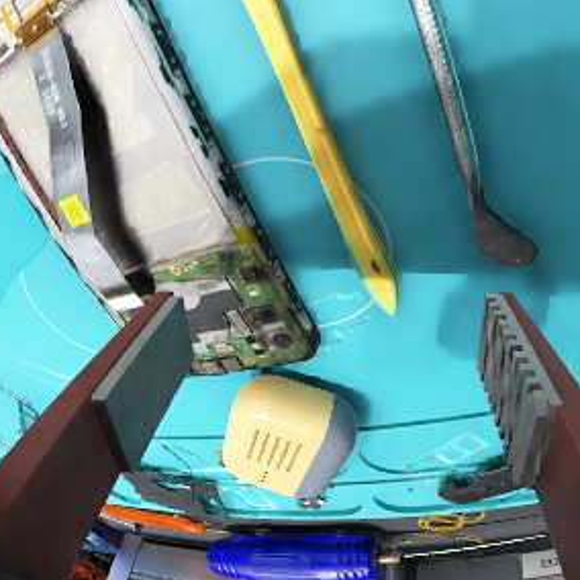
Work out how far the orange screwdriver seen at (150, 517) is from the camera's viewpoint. 32.4 cm
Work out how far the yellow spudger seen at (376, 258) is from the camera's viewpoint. 12.9 cm
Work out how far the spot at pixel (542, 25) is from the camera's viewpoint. 8.3 cm
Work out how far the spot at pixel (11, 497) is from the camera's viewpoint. 5.4 cm
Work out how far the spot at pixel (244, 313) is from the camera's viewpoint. 15.3 cm
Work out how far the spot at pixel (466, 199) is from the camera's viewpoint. 11.5 cm
